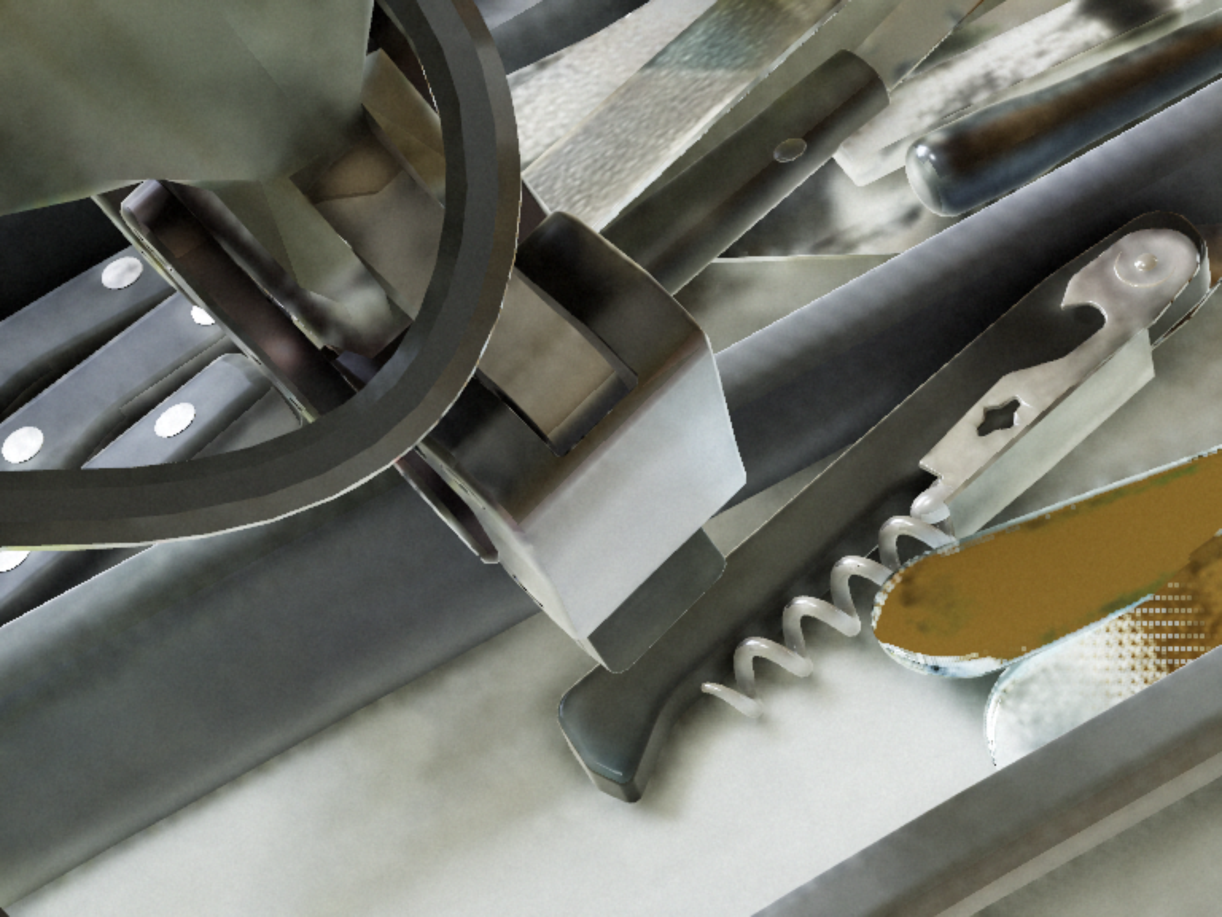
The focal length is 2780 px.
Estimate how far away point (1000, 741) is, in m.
0.393
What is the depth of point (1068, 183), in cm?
44.5
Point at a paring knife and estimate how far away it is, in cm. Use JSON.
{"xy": [756, 148], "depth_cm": 46.7}
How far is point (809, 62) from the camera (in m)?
0.504
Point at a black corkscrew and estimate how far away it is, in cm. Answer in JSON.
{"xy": [624, 723], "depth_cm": 40.7}
